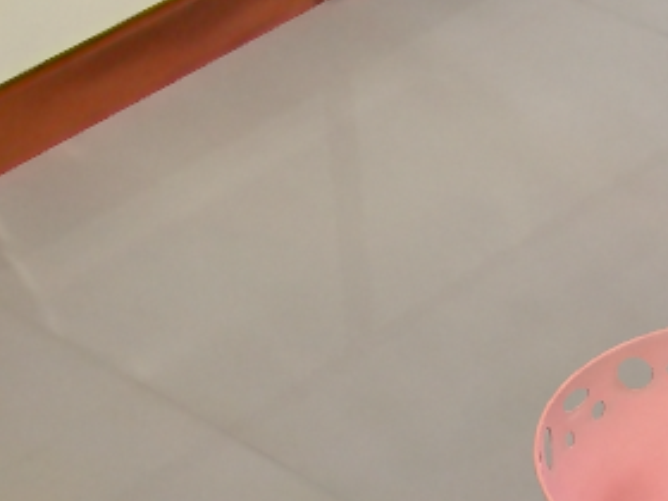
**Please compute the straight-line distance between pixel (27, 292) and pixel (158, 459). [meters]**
Approx. 0.31 metres

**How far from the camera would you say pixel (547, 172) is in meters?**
Approx. 2.95 metres

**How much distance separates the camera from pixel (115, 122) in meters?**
Approx. 3.10 metres

